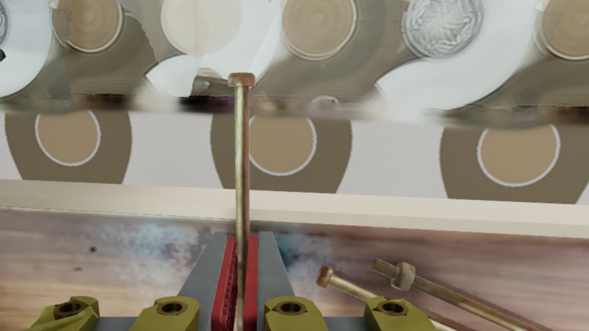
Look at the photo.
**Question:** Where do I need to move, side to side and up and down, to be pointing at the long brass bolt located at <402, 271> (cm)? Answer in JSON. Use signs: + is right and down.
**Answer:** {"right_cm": 5.7, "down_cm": 0.7}

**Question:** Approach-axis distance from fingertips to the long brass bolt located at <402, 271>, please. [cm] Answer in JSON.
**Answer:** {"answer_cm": 1.4}

